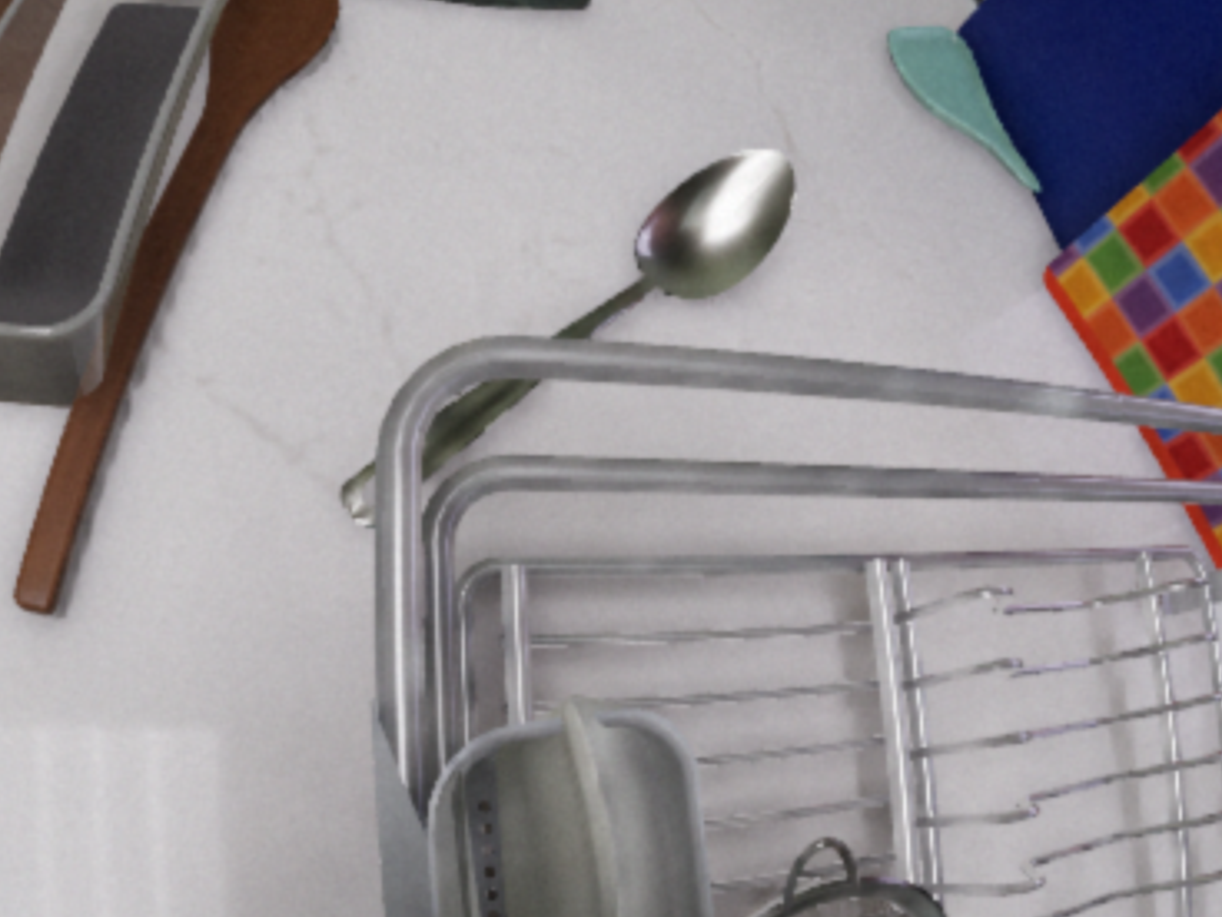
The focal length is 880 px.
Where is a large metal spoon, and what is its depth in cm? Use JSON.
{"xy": [692, 234], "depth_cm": 36.7}
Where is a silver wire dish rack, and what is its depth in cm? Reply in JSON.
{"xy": [410, 619], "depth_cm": 14.4}
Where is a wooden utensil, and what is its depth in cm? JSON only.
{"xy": [250, 34], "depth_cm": 32.9}
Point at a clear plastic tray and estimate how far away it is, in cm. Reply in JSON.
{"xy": [8, 244], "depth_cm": 25.9}
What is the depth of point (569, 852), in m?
0.14
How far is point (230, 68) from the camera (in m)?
0.32
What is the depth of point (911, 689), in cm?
27.7
